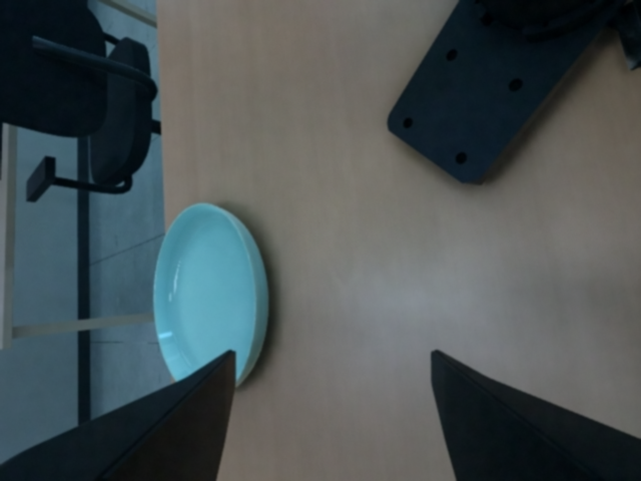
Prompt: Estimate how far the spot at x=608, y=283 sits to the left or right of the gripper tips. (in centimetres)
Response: 12.1 cm right

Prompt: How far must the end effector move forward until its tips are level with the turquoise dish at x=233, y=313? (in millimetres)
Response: roughly 210 mm

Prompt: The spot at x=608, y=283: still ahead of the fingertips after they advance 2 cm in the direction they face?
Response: yes

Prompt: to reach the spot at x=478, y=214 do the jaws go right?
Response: yes

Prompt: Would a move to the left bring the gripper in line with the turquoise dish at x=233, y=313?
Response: yes

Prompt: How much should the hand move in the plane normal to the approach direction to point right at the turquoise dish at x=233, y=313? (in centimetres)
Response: 8.4 cm left; 1.9 cm down

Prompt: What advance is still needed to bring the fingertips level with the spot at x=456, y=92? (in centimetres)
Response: roughly 6.4 cm

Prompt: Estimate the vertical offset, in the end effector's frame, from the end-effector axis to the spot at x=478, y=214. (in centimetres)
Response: 5.9 cm up

